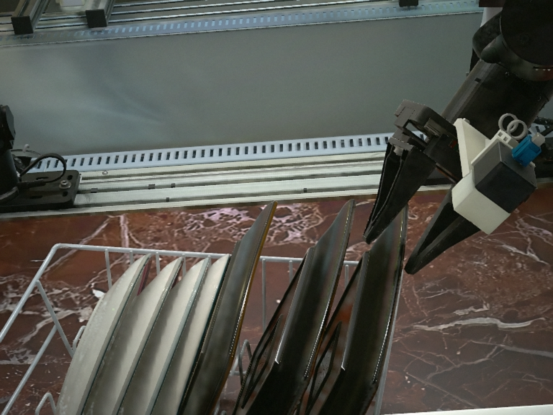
What distance is the white plate at 140,314 from the camera at, in cm?
Answer:
78.2 cm
What distance is the spot at pixel 412,373 from the camera at, in cm?
Answer:
94.5 cm
What distance is the black tray at 282,337 from the camera at, in cm?
Answer:
71.6 cm
